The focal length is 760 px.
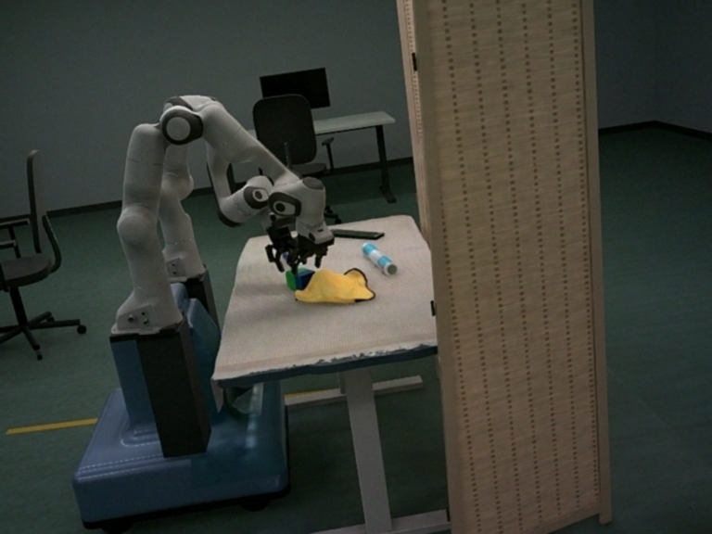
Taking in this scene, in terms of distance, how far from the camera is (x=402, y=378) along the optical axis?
3.40 metres

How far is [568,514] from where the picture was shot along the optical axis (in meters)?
2.29

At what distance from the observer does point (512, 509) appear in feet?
7.23

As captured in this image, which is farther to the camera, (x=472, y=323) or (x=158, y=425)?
(x=158, y=425)

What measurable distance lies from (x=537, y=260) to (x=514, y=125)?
0.37 m

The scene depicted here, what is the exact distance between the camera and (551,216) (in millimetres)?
2001

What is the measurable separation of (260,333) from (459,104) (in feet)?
2.98

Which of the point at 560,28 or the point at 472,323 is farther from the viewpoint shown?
the point at 472,323

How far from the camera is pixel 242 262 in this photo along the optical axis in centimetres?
298.3

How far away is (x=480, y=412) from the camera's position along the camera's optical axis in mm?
2079

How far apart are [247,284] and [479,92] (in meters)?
1.21

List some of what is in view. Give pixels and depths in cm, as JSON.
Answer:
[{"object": "folding screen", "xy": [497, 58], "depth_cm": 183.8}, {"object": "yellow cloth", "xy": [330, 288], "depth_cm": 241.8}, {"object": "long flat black bar", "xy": [360, 235], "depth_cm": 309.0}]

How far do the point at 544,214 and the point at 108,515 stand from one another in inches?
67.91

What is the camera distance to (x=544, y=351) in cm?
210.7

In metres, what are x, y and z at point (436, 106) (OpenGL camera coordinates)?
(0.193, 0.388, -1.823)

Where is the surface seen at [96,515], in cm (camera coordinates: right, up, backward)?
(-86.4, -83.0, -252.2)

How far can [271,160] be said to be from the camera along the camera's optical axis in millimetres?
2411

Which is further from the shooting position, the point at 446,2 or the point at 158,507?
the point at 158,507
